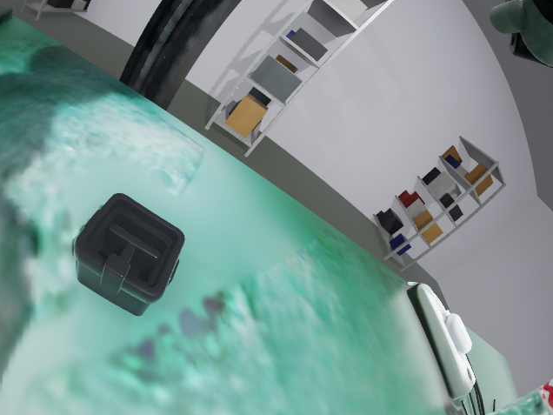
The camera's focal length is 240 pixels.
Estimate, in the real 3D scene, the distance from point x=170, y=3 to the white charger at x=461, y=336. 63.6 cm
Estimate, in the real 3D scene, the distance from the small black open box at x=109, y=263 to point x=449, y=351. 30.7 cm
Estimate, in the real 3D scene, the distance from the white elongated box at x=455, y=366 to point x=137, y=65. 65.4 cm
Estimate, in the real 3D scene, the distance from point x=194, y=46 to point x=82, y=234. 43.4 cm
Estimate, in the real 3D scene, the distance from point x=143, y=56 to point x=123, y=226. 43.0 cm
